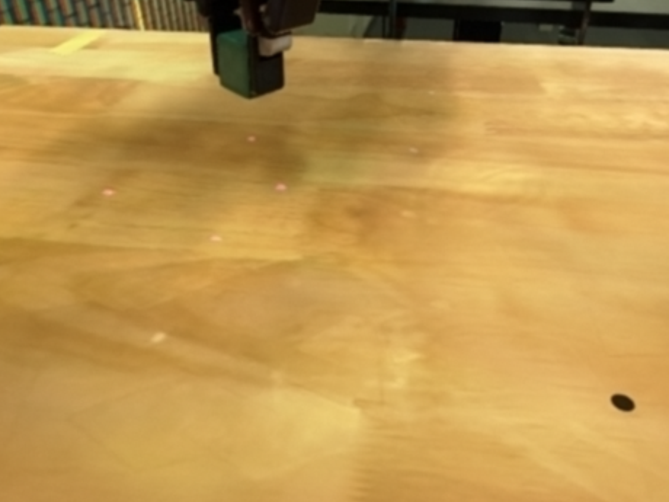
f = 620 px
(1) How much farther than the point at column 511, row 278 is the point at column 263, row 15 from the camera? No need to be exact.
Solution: around 0.04 m
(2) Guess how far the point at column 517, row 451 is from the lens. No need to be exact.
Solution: around 0.20 m
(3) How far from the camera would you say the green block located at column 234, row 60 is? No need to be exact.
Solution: around 0.36 m
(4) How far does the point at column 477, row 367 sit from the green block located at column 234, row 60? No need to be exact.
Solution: around 0.24 m
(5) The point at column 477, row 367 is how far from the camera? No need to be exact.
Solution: around 0.23 m
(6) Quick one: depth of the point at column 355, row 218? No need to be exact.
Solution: around 0.32 m
